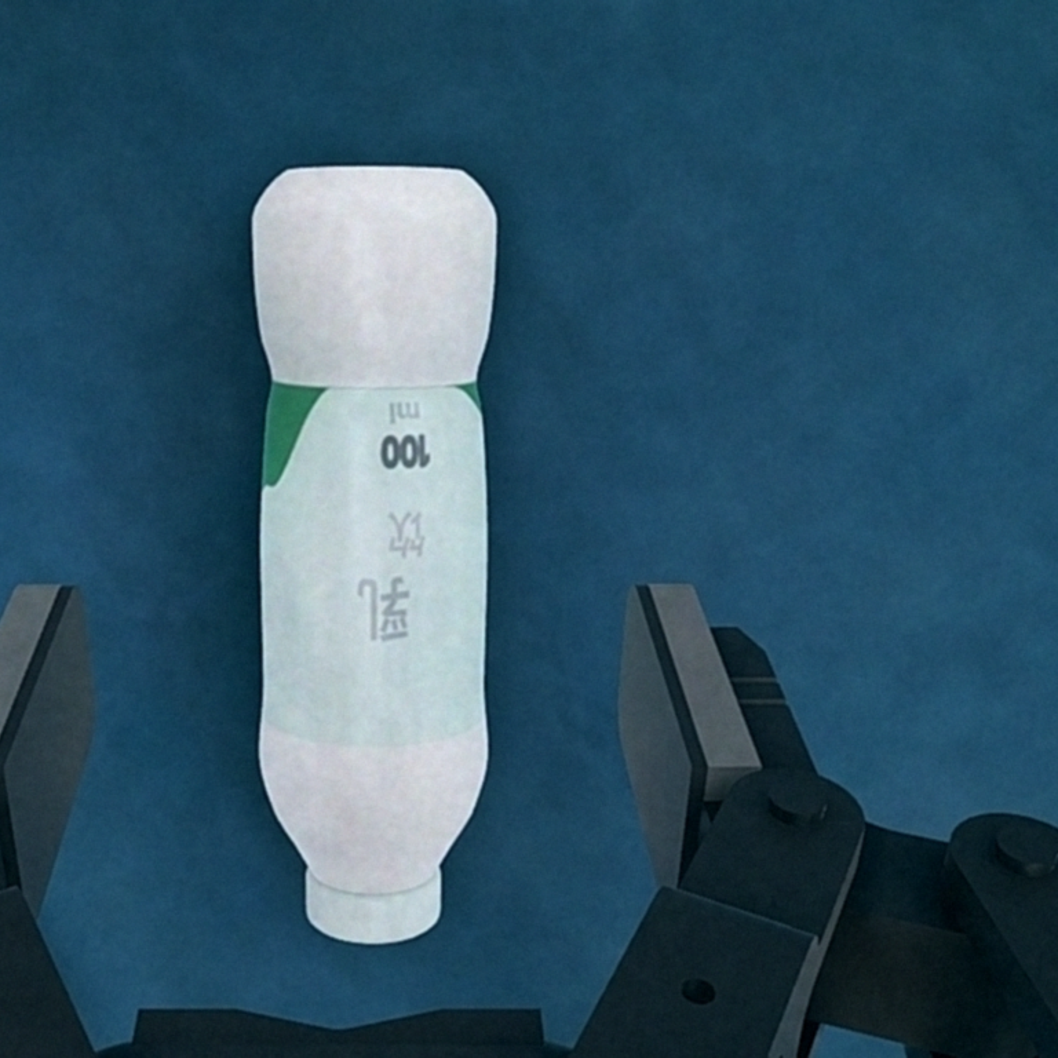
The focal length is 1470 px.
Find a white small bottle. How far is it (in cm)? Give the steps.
Location: (393, 274)
Endpoints: (374, 167), (374, 894)
Apparent size = 894 - 167 = 727 px
Actual size ≈ 10.9 cm
Distance from the camera = focal length · actual size / apparent size = 1470 · 10.9 / 727 = 22.0 cm
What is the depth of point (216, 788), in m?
0.257
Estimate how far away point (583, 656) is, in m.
0.253
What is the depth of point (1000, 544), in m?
0.250
